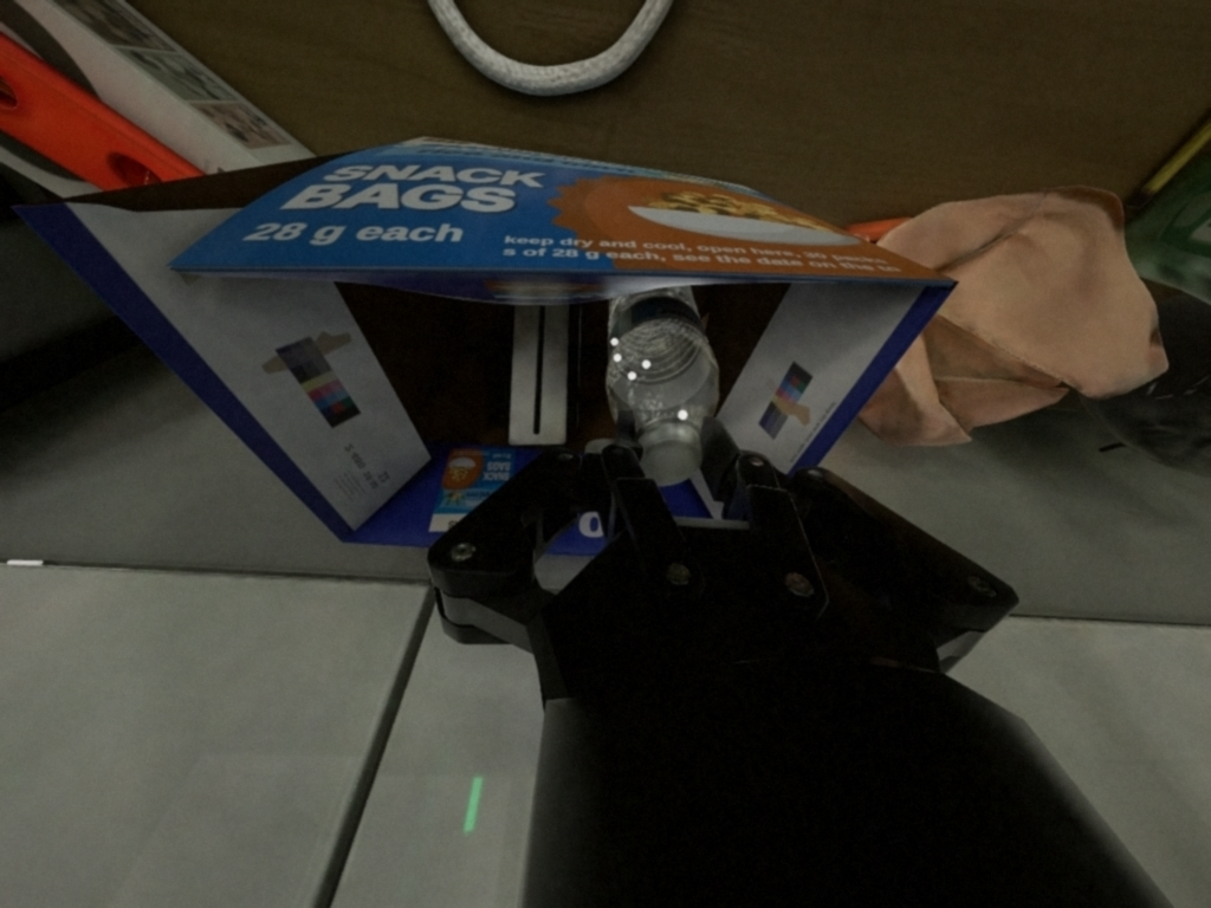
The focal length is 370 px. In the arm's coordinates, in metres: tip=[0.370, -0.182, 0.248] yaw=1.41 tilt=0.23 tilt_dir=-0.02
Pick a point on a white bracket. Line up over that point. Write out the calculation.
White bracket: pixel (518, 404)
Spot straight below the gripper: (639, 290)
Error right in the picture ≈ -0.088 m
Error up in the picture ≈ -0.055 m
Picture right, in the arm's axes = (cos(yaw), sin(yaw)) = (cos(1.41), sin(1.41)) = (0.160, 0.987)
Picture up, in the arm's axes = (-sin(yaw), cos(yaw)) = (-0.987, 0.160)
Move = error right × picture right + error up × picture up = -0.088 × (0.160, 0.987) + (-0.055) × (-0.987, 0.160) = (0.040, -0.096) m
Target = tip + move = (0.370, -0.182) + (0.040, -0.096) = (0.410, -0.278) m
Length of the move = √(0.040² + (-0.096)²) = 0.104 m
Already lined up (within 0.02 m)? 0.104 ≥ 0.02, so no
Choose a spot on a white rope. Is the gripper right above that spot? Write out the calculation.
White rope: pixel (525, 76)
Spot straight below the gripper: (639, 290)
Error right in the picture ≈ -0.087 m
Error up in the picture ≈ 0.119 m
Picture right, in the arm's axes = (cos(yaw), sin(yaw)) = (cos(1.41), sin(1.41)) = (0.160, 0.987)
Picture up, in the arm's axes = (-sin(yaw), cos(yaw)) = (-0.987, 0.160)
Move = error right × picture right + error up × picture up = -0.087 × (0.160, 0.987) + 0.119 × (-0.987, 0.160) = (-0.131, -0.067) m
Target = tip + move = (0.370, -0.182) + (-0.131, -0.067) = (0.239, -0.249) m
Length of the move = √((-0.131)² + (-0.067)²) = 0.147 m
Lined up (within 0.02 m)? 0.147 ≥ 0.02, so no
